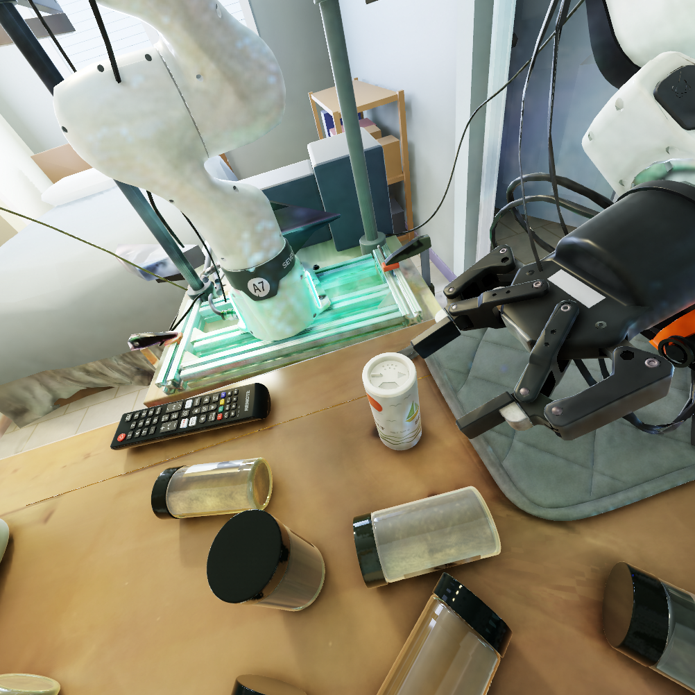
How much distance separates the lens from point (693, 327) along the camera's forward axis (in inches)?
7.82

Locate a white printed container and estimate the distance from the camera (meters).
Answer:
[404,423], 0.245 meters

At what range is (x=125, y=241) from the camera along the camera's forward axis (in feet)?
4.754

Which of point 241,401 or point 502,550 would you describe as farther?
point 241,401

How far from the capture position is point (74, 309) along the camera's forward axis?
4.771ft

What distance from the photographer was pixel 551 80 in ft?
0.657

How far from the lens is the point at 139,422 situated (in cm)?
34.6

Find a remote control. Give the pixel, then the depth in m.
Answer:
(161, 419), 0.340 m

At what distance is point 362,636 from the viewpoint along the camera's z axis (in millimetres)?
203

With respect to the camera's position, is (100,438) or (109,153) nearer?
(109,153)

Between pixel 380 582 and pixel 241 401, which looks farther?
pixel 241 401

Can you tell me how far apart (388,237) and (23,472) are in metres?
0.804

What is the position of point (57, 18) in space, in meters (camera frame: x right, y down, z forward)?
(-0.538, -0.611, 0.574)

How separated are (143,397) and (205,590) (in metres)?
1.862

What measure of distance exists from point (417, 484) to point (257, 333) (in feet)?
1.335

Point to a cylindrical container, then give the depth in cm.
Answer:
(435, 548), 19.4 cm

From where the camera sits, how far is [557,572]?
202 mm

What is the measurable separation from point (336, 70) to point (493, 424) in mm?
608

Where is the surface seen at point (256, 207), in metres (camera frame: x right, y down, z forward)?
(-0.127, -0.196, 0.429)

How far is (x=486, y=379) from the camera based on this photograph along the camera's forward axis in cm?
30.3
